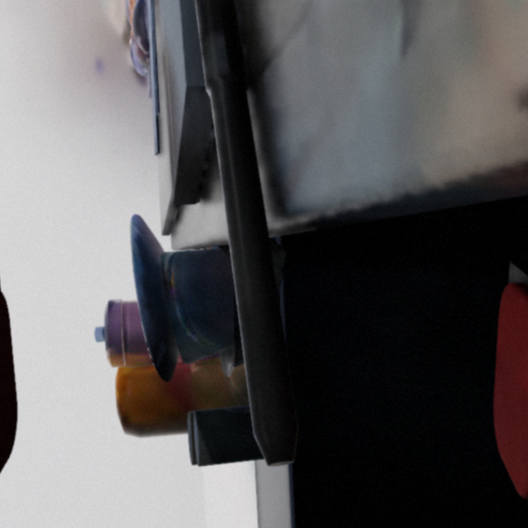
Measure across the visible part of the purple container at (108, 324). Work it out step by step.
Actual size ~ 9.9 cm
Edge pixels: (107, 302), (110, 365)
Size in pixels = sqrt((110 - 107)**2 + (365 - 302)**2) = 63 px
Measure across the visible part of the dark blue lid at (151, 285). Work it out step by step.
Actual size ~ 20.0 cm
Edge pixels: (141, 217), (166, 381)
Size in pixels = sqrt((166 - 141)**2 + (381 - 217)**2) = 166 px
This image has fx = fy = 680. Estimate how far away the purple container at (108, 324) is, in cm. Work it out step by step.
Distance from the camera = focal length * actual size / size in pixels = 680 * 9.9 / 63 = 106.9 cm
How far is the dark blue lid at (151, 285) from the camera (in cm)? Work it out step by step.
Distance from the camera = focal length * actual size / size in pixels = 680 * 20.0 / 166 = 81.9 cm
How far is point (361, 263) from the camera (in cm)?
67.1
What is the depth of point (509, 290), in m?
0.123
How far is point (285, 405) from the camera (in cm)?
12.9
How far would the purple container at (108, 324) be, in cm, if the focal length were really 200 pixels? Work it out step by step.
Distance from the camera = focal length * actual size / size in pixels = 200 * 9.9 / 63 = 31.4 cm
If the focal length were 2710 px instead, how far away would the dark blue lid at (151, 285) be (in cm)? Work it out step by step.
Distance from the camera = focal length * actual size / size in pixels = 2710 * 20.0 / 166 = 326.5 cm
